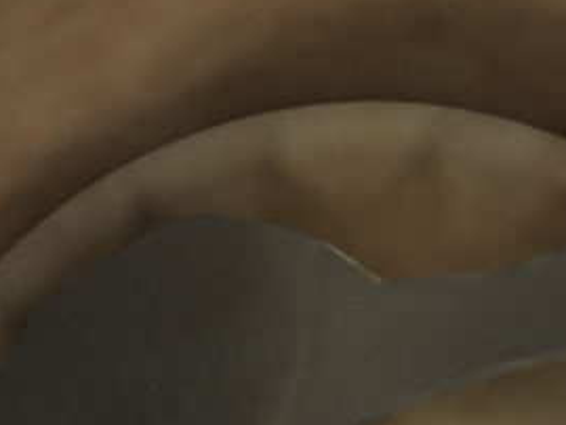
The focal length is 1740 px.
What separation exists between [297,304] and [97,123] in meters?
0.033

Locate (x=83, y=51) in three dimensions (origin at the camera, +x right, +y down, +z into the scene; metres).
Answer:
(-0.013, -0.010, 0.111)

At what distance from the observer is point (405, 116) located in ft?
0.398

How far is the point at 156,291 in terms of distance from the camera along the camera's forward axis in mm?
105

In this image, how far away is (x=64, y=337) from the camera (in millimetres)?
111

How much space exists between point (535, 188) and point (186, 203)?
24 millimetres

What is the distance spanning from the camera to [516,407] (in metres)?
0.112

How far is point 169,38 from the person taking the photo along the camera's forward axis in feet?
0.372

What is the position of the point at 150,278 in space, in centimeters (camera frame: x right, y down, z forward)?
(-0.8, 0.4, 10.5)

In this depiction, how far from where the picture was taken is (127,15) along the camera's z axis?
0.361ft

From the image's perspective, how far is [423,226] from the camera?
118mm

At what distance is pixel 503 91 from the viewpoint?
11.8 centimetres

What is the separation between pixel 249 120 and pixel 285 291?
3.3cm

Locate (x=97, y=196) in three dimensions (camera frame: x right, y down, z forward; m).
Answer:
(-0.013, -0.001, 0.121)

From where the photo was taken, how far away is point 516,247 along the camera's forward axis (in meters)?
0.117
